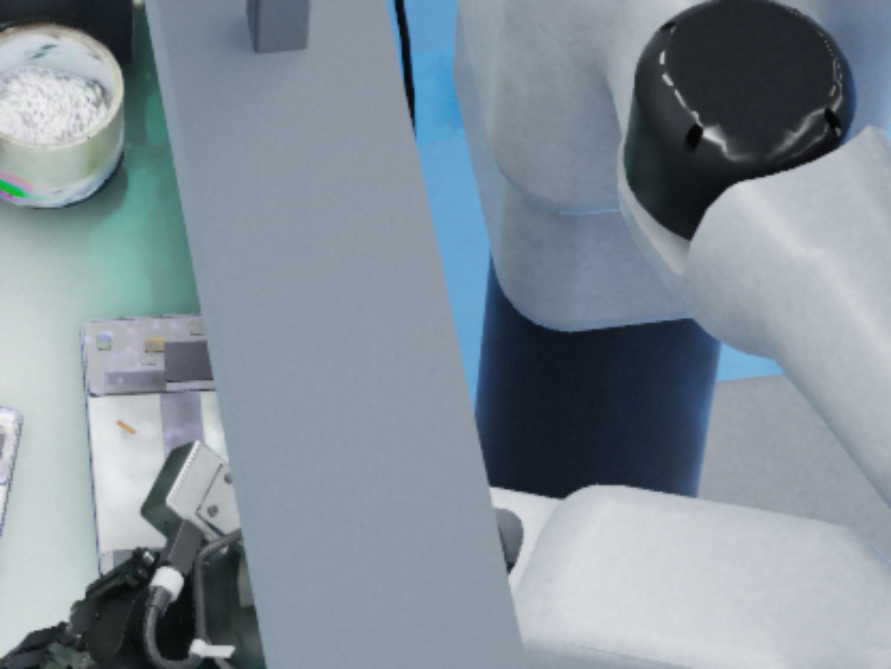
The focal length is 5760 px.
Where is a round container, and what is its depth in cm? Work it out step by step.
Position in the image: (39, 118)
Edge pixels: (50, 23), (56, 209)
Size in the image = √((56 - 50)² + (209 - 23)²) = 186 px
Physical size ≈ 9.9 cm
Distance = focal length · physical size / size in the image = 5760 · 9.9 / 186 = 306.6 cm
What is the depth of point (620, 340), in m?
3.021
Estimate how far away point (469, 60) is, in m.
2.958
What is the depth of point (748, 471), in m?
3.569
